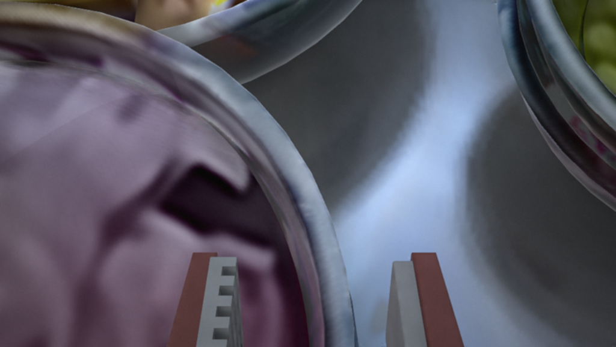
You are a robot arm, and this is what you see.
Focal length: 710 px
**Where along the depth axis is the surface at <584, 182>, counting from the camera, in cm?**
21.8 cm

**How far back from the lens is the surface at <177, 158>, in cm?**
16.2 cm

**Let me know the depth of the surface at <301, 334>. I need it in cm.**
16.3 cm

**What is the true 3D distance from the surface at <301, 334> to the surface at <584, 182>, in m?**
0.108 m

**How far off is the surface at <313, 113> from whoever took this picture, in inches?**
11.5 in

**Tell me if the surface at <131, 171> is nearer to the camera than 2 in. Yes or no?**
No

